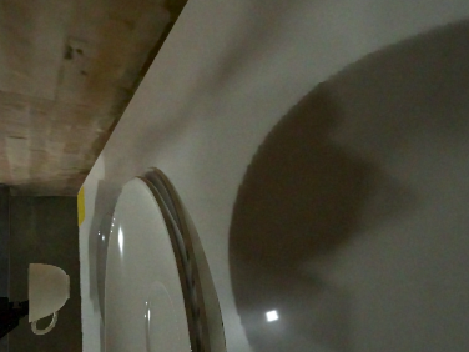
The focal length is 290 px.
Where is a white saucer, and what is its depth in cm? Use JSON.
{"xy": [213, 351], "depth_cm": 6.7}
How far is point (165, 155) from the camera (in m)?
0.271
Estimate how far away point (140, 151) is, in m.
0.331
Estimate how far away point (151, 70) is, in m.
0.301
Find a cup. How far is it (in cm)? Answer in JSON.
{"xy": [51, 286], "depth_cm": 52.4}
